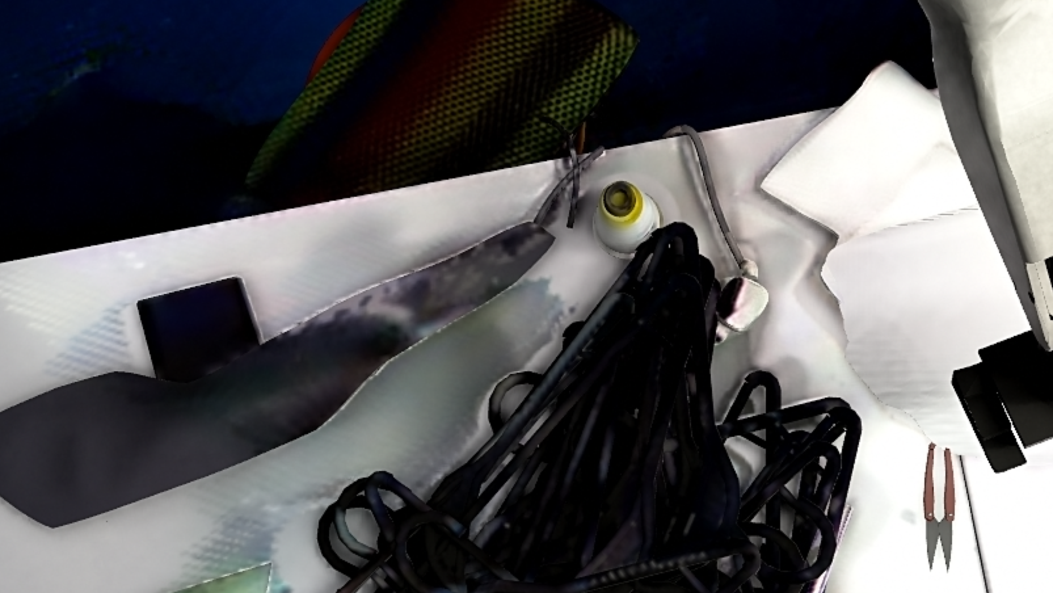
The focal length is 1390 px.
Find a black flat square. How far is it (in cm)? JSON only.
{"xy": [228, 328], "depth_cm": 124.5}
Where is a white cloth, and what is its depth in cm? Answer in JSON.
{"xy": [868, 151], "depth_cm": 118.2}
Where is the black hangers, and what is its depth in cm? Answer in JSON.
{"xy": [703, 517], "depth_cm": 113.8}
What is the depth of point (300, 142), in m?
1.483
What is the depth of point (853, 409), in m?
1.170
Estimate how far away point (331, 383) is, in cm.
119.7
